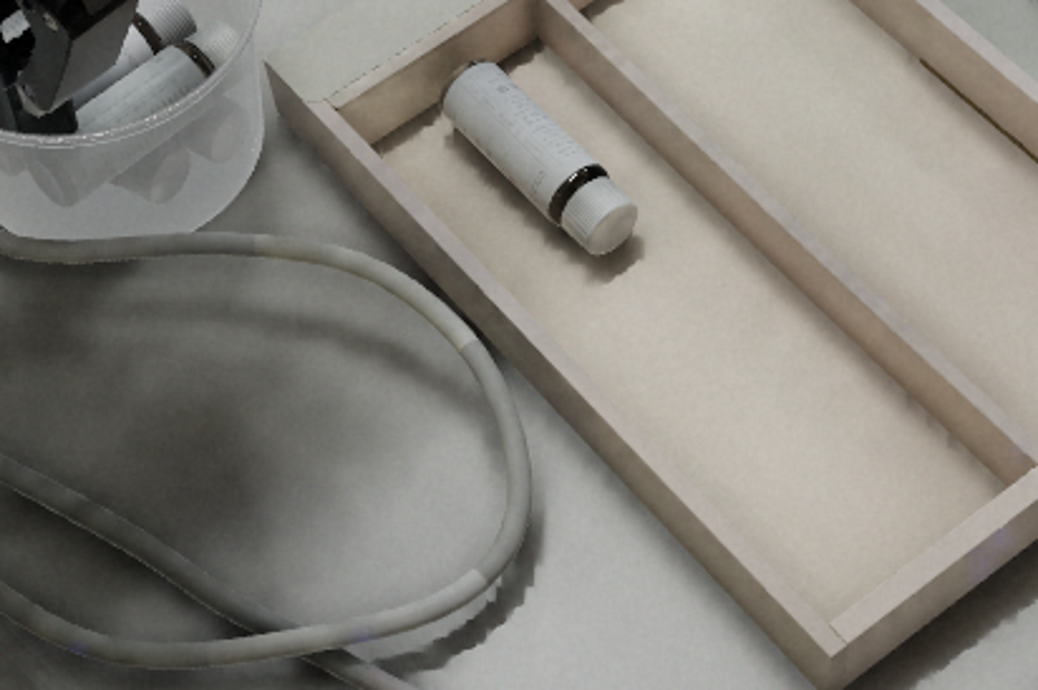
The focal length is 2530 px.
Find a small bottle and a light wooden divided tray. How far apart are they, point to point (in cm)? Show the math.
Small bottle: at (510, 129), depth ≈ 81.0 cm
Light wooden divided tray: at (757, 384), depth ≈ 77.6 cm
Offset across the image ≈ 11.0 cm
Depth offset = 81.0 - 77.6 = 3.4 cm
Distance = √(offset across the image² + depth offset²) = √(11.0² + 3.4²) = 11.5 cm
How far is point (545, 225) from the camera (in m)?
0.82
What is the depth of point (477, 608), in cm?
73.8
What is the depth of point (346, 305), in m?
0.81
